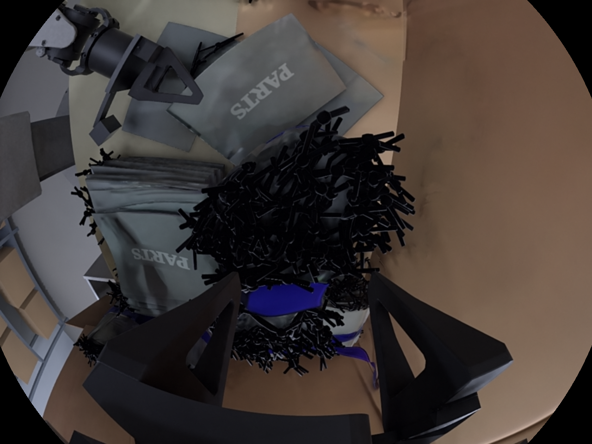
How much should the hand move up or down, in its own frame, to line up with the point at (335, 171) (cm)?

up by 4.6cm

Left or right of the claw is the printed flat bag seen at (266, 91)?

left

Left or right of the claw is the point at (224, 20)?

left

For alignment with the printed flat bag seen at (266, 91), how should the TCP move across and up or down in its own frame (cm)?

left by 4.7cm / up by 10.9cm

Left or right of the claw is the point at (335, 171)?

right

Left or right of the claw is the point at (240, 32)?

left

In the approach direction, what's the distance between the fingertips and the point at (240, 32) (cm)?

approx. 24.1cm

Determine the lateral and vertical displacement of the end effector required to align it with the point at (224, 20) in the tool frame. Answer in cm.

left by 11.5cm / up by 23.6cm

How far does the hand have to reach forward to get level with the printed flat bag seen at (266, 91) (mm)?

approx. 202mm

